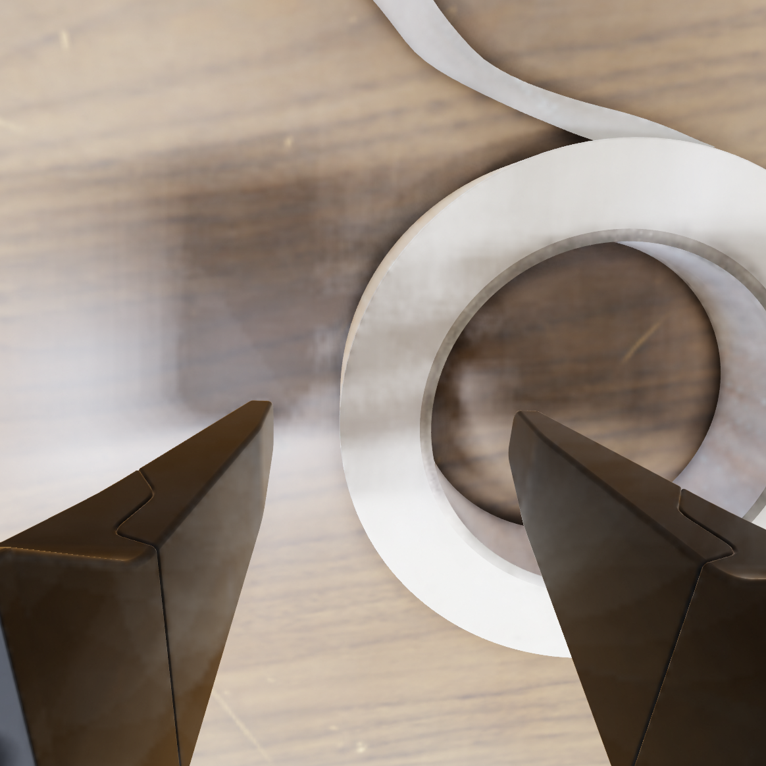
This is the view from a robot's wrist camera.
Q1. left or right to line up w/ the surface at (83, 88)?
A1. Left.

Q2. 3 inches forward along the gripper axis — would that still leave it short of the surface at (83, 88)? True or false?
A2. False.

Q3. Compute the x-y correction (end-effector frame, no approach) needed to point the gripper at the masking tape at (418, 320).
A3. Right by 0.2 inches; up by 0.7 inches.

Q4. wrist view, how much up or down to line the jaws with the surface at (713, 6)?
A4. Up by 3.1 inches.

